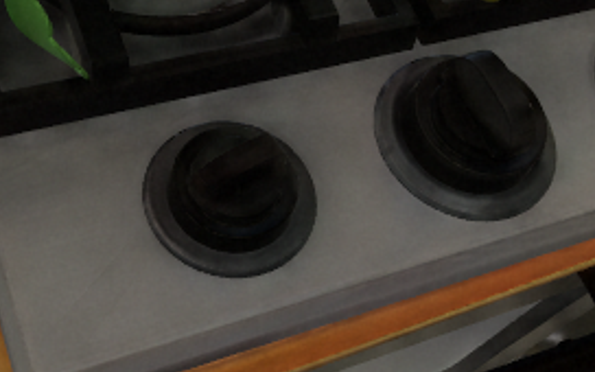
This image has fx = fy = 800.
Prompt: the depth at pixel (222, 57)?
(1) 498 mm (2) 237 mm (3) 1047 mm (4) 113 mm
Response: (2)

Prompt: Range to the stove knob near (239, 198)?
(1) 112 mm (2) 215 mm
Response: (2)

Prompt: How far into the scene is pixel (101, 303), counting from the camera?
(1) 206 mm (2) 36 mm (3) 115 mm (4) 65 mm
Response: (1)

